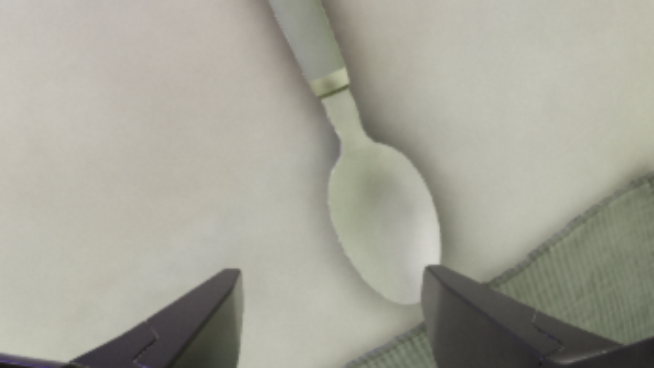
Which way is the utensil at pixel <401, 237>, left or right of the gripper jaws?

Right.

Which way is the spot at pixel <619, 124>, left or right of the gripper jaws?

Right.

Which way is the spot at pixel <155, 299>, left or right of the gripper jaws?

Left.

Find the depth of the spot at pixel <619, 124>.

Roughly 5.8 inches.

What forward advance puts the fingertips level with the utensil?

Roughly 1.3 inches.

Tell me the along-axis distance from the gripper's tips to the spot at pixel <155, 299>.

Roughly 1.2 inches.

